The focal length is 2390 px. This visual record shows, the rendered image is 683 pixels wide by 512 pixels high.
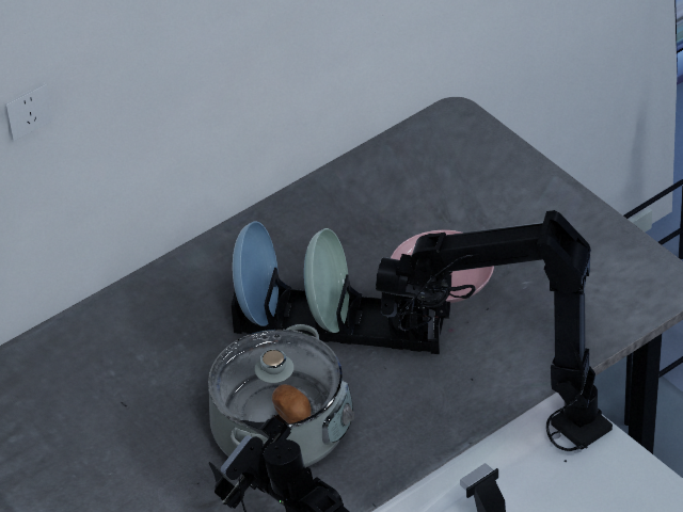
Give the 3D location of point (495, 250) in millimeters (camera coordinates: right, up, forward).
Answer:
(263, 10, 4074)

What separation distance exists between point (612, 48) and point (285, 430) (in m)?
1.612

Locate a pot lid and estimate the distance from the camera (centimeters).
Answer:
[249,389], 422.2 centimeters

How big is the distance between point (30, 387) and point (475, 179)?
39.59 inches

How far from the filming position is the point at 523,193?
478.5 centimetres

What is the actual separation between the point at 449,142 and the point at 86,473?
109.9 cm

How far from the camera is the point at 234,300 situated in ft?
14.751

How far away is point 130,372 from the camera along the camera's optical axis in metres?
4.480

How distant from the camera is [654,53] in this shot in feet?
17.744

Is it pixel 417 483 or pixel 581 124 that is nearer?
pixel 417 483

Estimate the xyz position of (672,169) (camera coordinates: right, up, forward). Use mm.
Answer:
(792, 208, 5713)

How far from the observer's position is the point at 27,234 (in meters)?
4.433

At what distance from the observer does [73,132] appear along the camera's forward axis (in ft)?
14.328

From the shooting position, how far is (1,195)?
4.337 metres

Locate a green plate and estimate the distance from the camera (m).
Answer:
(322, 246), 4.523 m

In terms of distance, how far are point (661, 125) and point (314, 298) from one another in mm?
1478

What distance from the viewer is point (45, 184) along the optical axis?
4393 millimetres

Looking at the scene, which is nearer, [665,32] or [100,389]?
[100,389]
